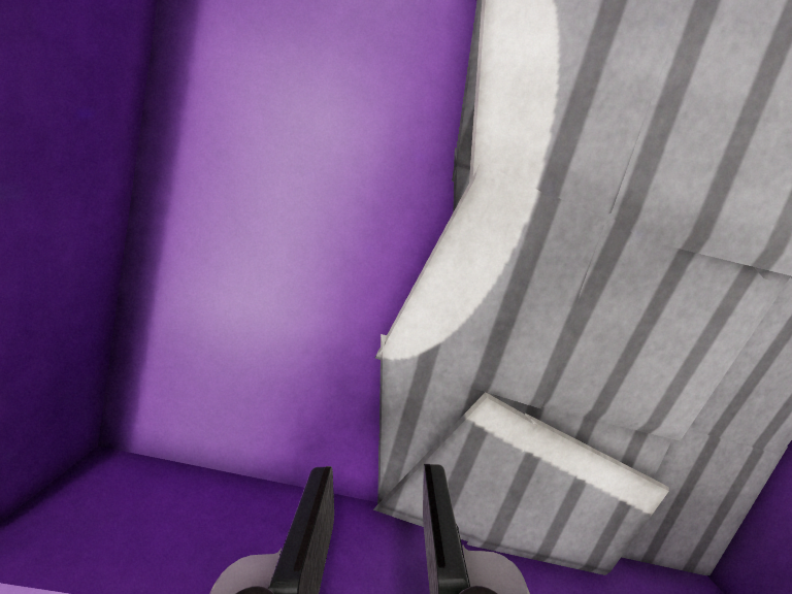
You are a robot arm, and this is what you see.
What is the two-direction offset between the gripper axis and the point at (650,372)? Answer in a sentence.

The in-plane displacement from the gripper axis to the point at (650,372) amounts to 112mm to the right and 25mm up.

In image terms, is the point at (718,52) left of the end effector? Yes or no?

no

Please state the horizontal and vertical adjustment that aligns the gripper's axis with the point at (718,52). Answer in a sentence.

The in-plane displacement from the gripper axis to the point at (718,52) amounts to 110mm to the right and 140mm up.

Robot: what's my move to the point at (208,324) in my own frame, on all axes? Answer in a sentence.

The move is 76mm to the left, 44mm up and 45mm forward.

